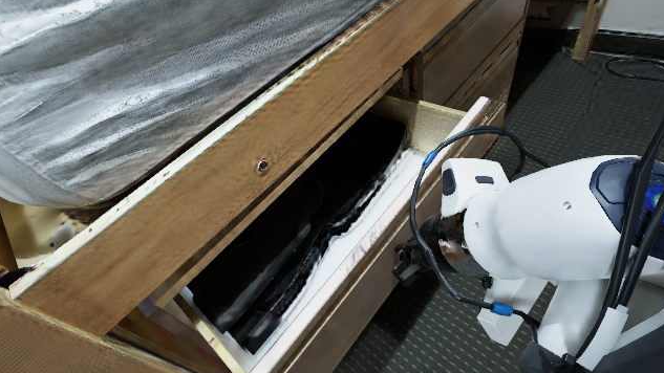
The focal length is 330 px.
estimated depth of the dark gray clothing at 261,250	0.566 m
farther-by pixel 563,78 vs pixel 414,365	0.680 m
sensor-to-pixel 153,139 distance	0.322 m
3D dist pixel 245,237 to the dark gray clothing at 261,250	0.091 m
lens-to-pixel 469,137 distance	0.615 m
pixel 142,241 depth	0.335 m
